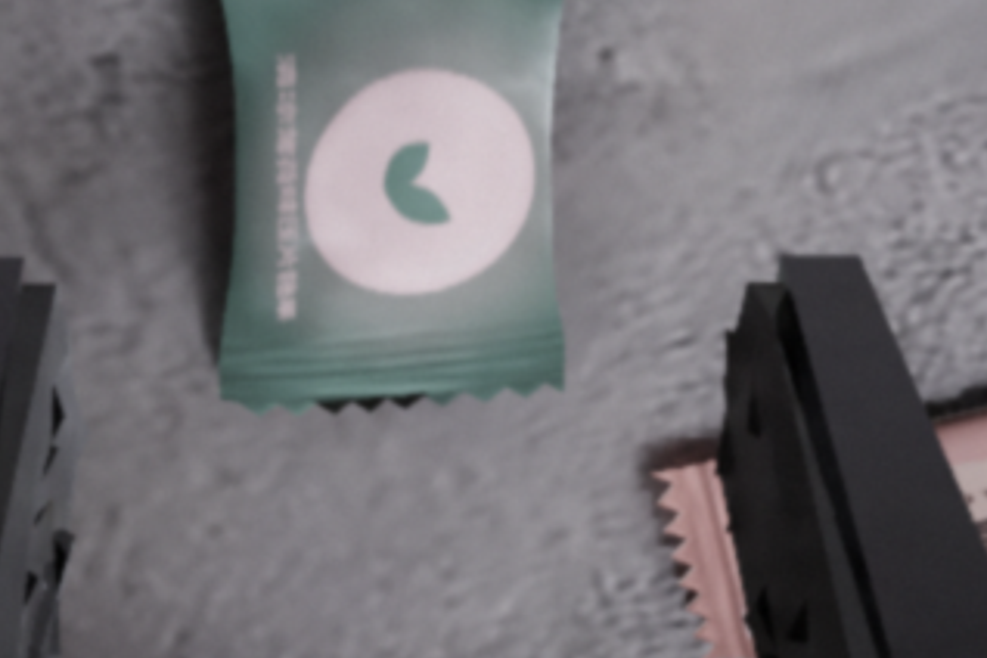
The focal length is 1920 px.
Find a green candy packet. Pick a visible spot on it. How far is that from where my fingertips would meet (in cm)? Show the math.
Where the fingertips would meet: pixel (400, 369), depth ~ 11.2 cm
Green candy packet: pixel (395, 4), depth ~ 13.8 cm
Ahead = object depth - fingertip depth = 13.8 - 11.2 = 2.6 cm
Right of the fingertips ~ 0.1 cm
Down from the fingertips ~ -2.3 cm
Total distance = sqrt(ahead**2 + right**2 + down**2) = sqrt(2.6**2 + 0.1**2 + (-2.3)**2) = 3.5 cm
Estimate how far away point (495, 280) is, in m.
0.150
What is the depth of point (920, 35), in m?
0.144
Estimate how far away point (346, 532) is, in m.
0.163
